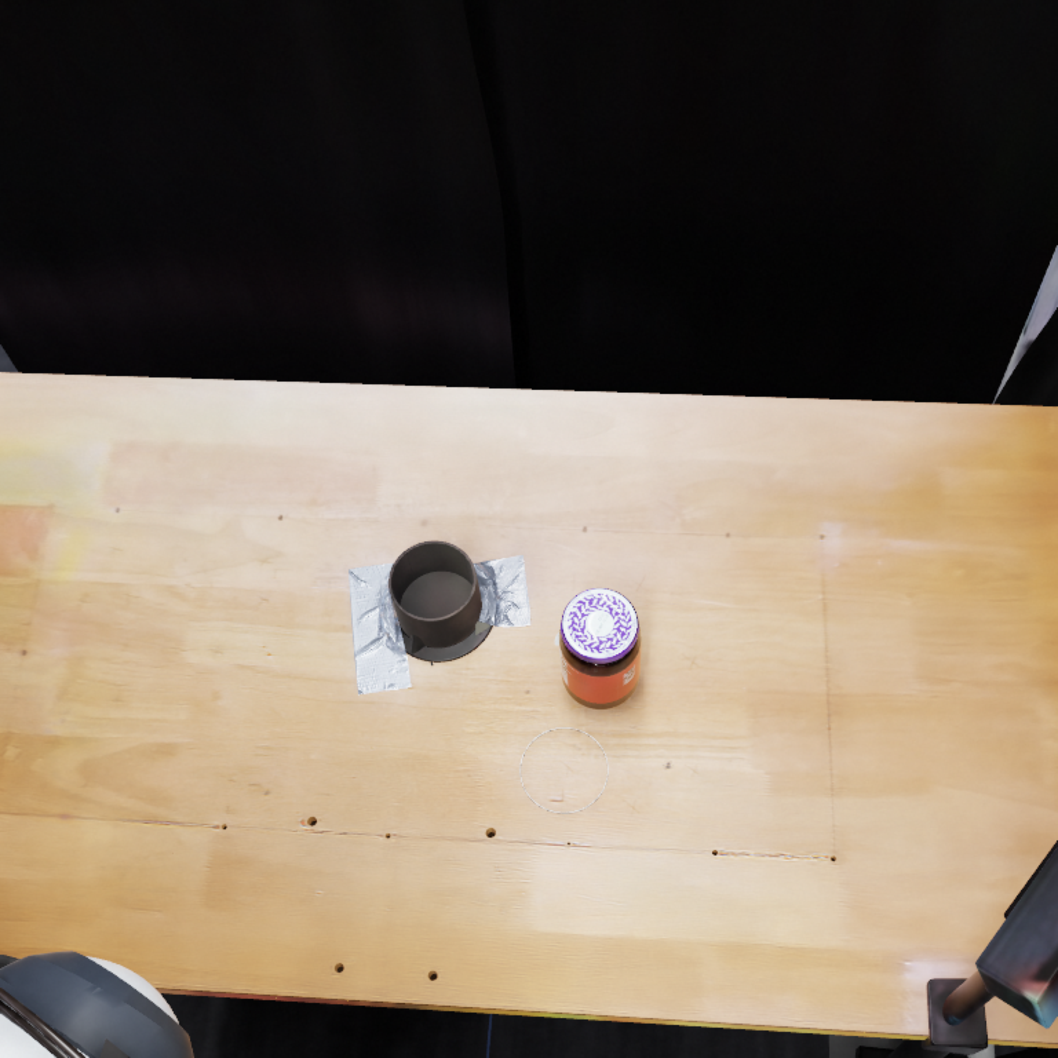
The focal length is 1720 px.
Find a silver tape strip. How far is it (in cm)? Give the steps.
Position in the image: (387, 656)
Endpoints: (352, 631), (399, 626)
Size in pixels = sqrt((399 - 352)^2 + (631 - 626)^2) = 47 px
Real size: about 4.5 cm
Distance = focal length * real size / size in pixels = 1720 * 4.5 / 47 = 164.7 cm
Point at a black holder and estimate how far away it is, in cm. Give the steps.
Position in the image: (440, 598)
Endpoints: (419, 542), (455, 659)
Size in pixels = sqrt((455 - 419)^2 + (659 - 542)^2) = 122 px
Real size: about 11.4 cm
Distance = focal length * real size / size in pixels = 1720 * 11.4 / 122 = 160.7 cm
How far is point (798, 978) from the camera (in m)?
1.447
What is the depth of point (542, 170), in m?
1.860
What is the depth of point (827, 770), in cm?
152.0
